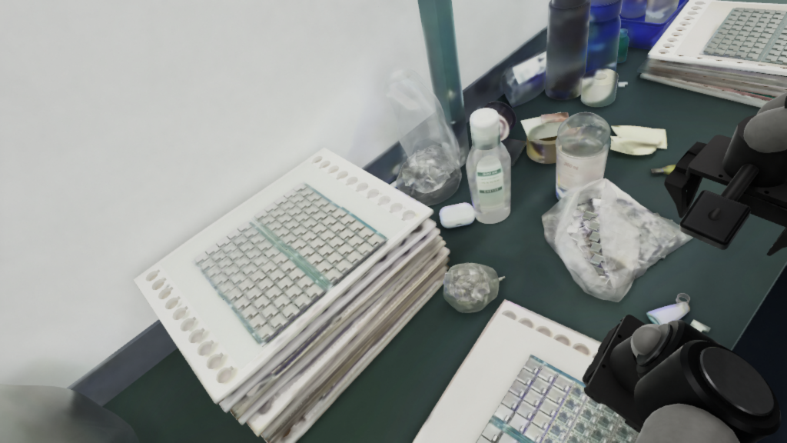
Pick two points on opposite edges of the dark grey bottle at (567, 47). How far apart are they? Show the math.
Actual size ≈ 20.9 cm
Opposite edges: (565, 99), (569, 7)
Apparent size = sqrt((569 - 565)^2 + (99 - 7)^2) = 92 px
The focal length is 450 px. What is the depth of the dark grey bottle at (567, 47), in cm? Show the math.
Depth = focal length * actual size / apparent size = 450 * 20.9 / 92 = 102.2 cm
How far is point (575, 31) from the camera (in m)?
0.939
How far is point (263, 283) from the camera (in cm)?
61.8
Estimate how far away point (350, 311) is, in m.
0.623
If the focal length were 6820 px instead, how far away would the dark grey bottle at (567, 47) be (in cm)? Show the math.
Depth = focal length * actual size / apparent size = 6820 * 20.9 / 92 = 1549.3 cm
